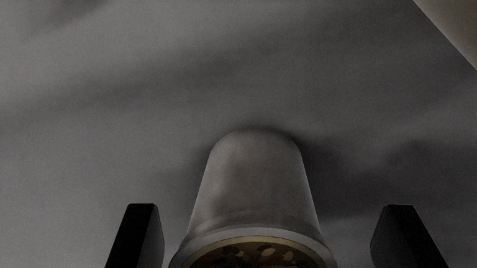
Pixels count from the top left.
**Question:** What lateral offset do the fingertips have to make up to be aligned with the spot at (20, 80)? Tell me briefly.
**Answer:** I'd say 8 centimeters to the left.

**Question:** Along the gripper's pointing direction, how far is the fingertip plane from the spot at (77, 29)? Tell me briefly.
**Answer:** Around 3 centimeters forward.

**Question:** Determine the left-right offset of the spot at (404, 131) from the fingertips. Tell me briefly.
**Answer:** Something like 5 centimeters to the right.

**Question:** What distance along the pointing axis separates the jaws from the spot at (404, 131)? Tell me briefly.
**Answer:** 3 centimeters from the fingertips.

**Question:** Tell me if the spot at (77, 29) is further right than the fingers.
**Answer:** No

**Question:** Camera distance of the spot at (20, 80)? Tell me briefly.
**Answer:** About 11 centimeters.

